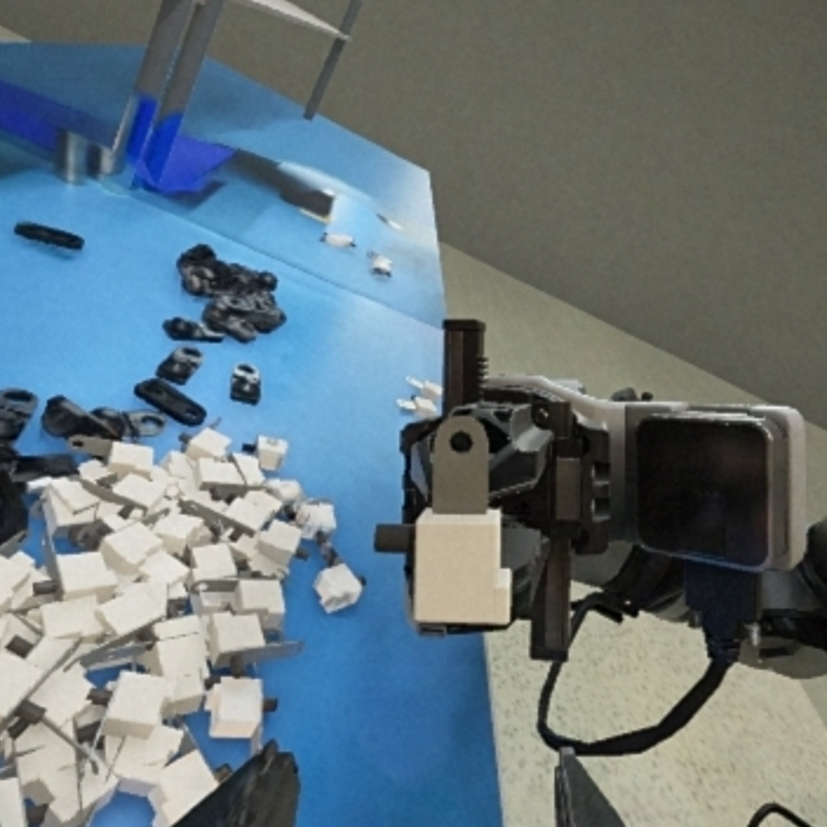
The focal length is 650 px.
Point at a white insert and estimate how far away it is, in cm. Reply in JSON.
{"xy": [445, 560], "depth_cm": 10.8}
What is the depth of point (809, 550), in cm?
33.0
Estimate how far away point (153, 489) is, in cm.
30.5
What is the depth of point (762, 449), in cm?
17.8
